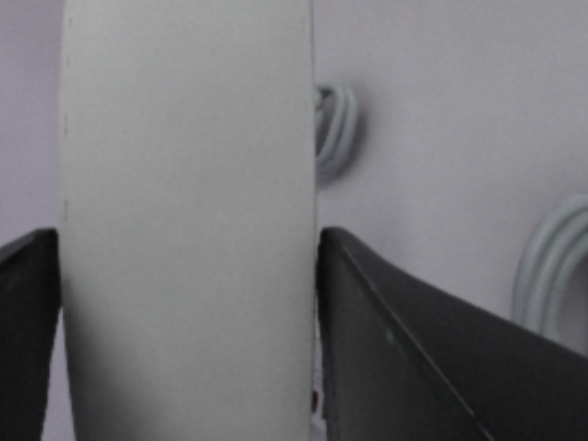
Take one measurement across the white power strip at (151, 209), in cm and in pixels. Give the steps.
Actual size ≈ 4.8 cm
Opposite edges: (58, 209), (315, 209)
Size in pixels = 315 - 58 = 257 px
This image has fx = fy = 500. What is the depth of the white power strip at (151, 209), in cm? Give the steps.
Depth = focal length · actual size / size in pixels = 500 · 4.8 / 257 = 9.3 cm
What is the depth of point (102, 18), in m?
0.09
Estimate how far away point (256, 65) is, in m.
0.09
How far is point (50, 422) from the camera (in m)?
0.42
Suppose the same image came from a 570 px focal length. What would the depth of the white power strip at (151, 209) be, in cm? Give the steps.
Depth = focal length · actual size / size in pixels = 570 · 4.8 / 257 = 10.6 cm
